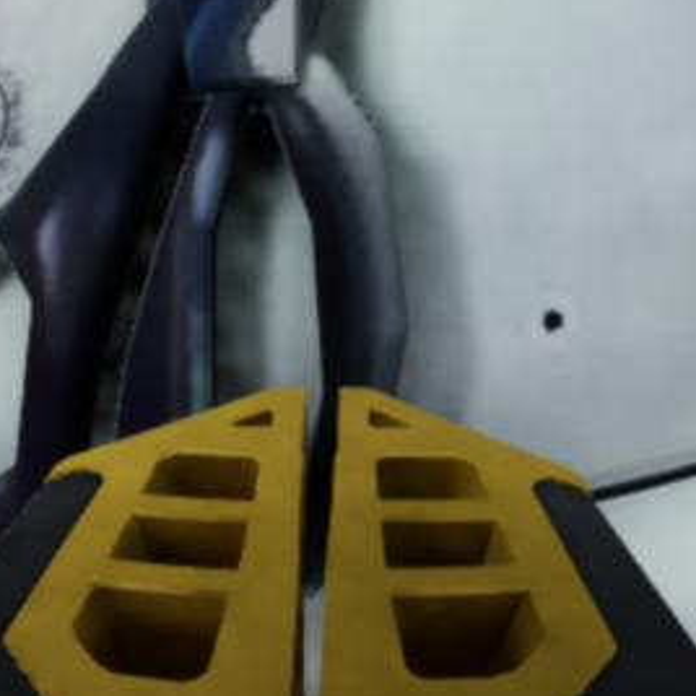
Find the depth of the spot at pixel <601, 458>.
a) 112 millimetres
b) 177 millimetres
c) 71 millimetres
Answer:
a
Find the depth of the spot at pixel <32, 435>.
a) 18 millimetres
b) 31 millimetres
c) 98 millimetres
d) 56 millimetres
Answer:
c
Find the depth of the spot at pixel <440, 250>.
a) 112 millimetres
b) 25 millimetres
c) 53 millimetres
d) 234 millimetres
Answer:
a
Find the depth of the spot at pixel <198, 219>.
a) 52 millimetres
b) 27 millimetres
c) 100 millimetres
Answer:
c
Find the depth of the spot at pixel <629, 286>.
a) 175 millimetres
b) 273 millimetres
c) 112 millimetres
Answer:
c
